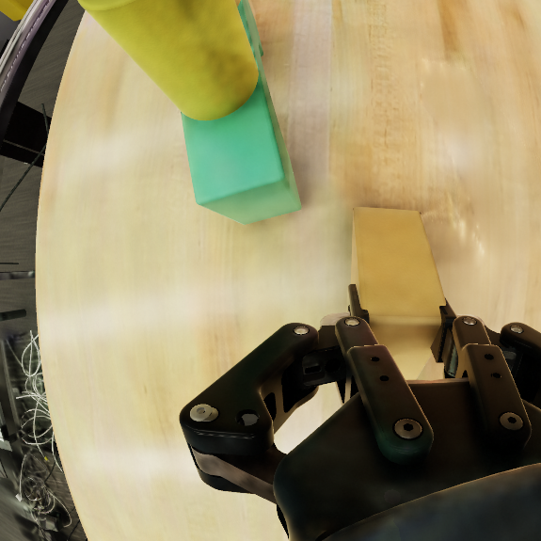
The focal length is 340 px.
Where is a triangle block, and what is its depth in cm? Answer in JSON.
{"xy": [385, 267], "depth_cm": 15.0}
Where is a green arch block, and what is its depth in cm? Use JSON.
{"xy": [228, 151], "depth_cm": 12.5}
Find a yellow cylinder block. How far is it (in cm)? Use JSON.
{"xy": [169, 41], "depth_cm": 7.0}
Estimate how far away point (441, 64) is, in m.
0.19
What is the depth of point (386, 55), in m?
0.19
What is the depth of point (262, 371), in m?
0.10
